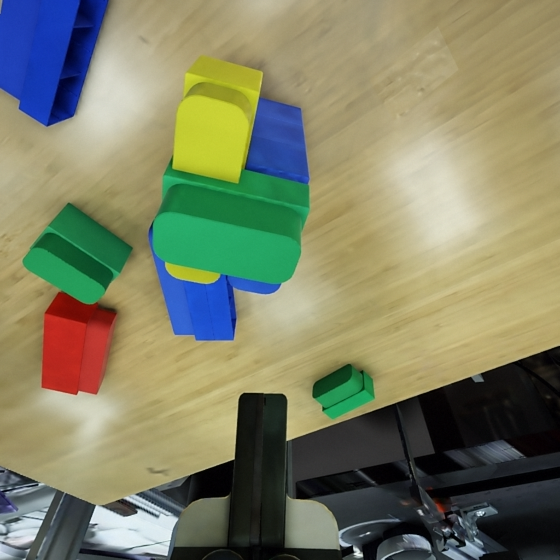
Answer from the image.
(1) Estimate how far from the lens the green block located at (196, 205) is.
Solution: 15.3cm
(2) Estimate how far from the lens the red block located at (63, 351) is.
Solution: 39.6cm
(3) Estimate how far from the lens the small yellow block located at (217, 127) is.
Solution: 15.3cm
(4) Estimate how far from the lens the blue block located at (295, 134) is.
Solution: 22.9cm
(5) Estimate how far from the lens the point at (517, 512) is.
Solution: 55.5cm
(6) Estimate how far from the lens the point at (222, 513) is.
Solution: 9.0cm
